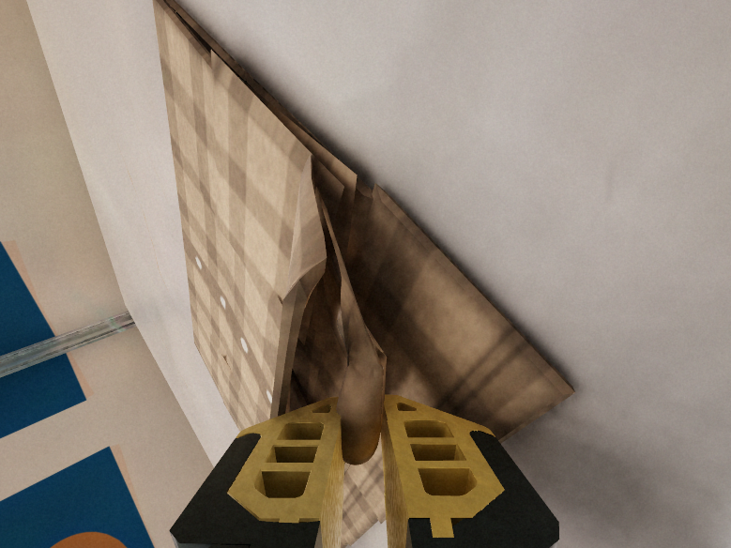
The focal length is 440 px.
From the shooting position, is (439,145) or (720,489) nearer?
(720,489)

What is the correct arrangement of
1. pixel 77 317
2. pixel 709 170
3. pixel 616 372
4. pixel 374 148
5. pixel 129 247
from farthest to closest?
pixel 77 317
pixel 129 247
pixel 374 148
pixel 616 372
pixel 709 170

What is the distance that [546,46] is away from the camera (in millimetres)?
82

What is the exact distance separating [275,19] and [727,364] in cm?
14.9

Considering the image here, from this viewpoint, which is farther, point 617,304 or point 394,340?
point 394,340

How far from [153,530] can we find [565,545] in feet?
2.565

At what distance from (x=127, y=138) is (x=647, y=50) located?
37.7 cm

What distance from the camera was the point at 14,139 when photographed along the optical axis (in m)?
0.588

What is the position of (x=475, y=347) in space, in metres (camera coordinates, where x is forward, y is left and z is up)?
(0.114, -0.029, -0.020)

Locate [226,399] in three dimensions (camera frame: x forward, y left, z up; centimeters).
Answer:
(35.2, 11.5, -10.4)

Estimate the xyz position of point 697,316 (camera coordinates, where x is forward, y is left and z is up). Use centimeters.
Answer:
(7.6, -5.8, -0.8)

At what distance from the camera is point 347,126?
134mm

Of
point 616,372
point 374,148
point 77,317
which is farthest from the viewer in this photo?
point 77,317

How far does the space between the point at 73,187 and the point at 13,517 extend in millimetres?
529

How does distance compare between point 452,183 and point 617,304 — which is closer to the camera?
point 617,304

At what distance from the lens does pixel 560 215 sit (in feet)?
0.294

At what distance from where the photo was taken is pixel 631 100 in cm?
7.4

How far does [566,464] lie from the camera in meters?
0.109

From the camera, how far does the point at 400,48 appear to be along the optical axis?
108 millimetres

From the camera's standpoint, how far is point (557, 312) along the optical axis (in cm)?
9.7

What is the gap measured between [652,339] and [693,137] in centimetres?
3.6

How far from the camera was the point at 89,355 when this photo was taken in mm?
869

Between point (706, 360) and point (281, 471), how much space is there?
0.271 ft
